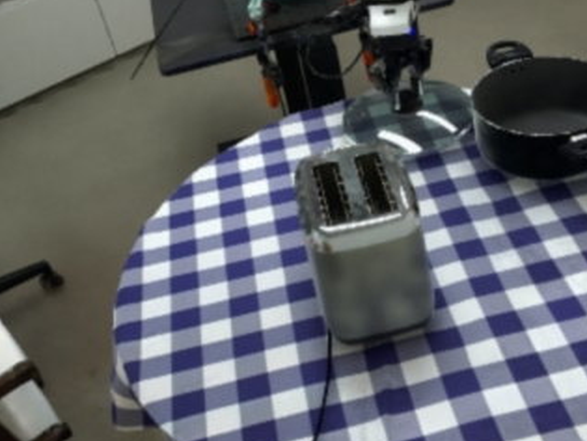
1. Judging from the image, how far is the silver toaster seen at (360, 203) from the black cooking pot seen at (533, 118), in cm?
55 cm
2. What's the distance to the silver toaster seen at (360, 203) from the camera position, in cm?
105 cm
3. Guess how far the surface at (431, 187) is from the lens. (in cm)
135 cm
4. i need the depth for the surface at (418, 244)
(in cm)
104 cm
5. In three-dimensional space, how far apart are the surface at (295, 64) and the surface at (176, 341), in cm?
158 cm
6. At what distance from the camera does the black cooking pot seen at (533, 118) appear, in cm?
144 cm
7. For my depth test, please say which of the surface at (254, 170) and the surface at (176, 341) is the farther object.
the surface at (254, 170)
8. Distance of the surface at (546, 88) from the lens, in cm?
143 cm
